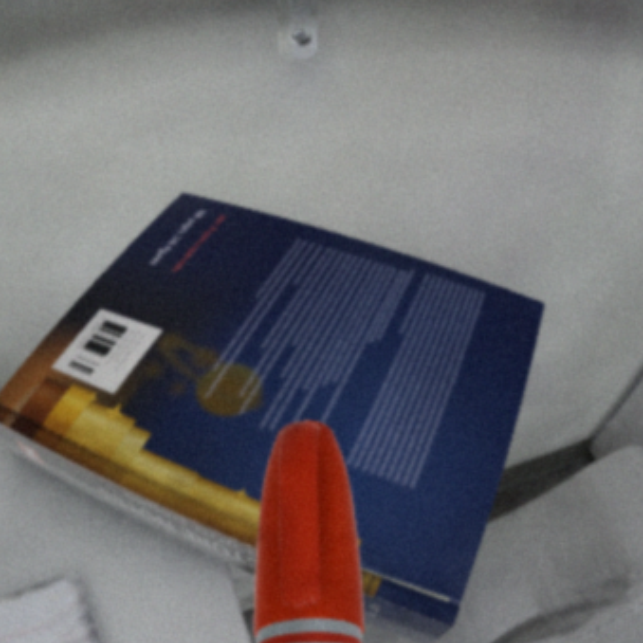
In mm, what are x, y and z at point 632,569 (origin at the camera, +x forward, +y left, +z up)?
(256, -173, -129)

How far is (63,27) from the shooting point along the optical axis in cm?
33.6

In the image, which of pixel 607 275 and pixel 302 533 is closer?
pixel 302 533

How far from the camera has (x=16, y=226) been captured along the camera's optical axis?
0.434 meters

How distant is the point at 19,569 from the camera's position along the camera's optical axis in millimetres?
234

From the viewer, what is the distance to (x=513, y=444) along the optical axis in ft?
3.831

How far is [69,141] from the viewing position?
40.1 centimetres

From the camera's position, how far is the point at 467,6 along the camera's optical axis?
423 mm

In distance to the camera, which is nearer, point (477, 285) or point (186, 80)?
point (477, 285)

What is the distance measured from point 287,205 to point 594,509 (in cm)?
37.2

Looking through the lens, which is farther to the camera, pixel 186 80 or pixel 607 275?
pixel 607 275

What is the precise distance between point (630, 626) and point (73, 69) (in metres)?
0.502

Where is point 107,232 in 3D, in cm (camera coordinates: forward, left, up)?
(47.6, 18.8, 8.3)

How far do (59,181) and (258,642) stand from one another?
0.424 metres

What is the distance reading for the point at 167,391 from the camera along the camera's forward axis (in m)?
0.257

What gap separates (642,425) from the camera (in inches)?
44.39

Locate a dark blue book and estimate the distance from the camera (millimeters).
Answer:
(298, 315), 292 millimeters

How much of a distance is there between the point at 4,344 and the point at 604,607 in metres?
0.562
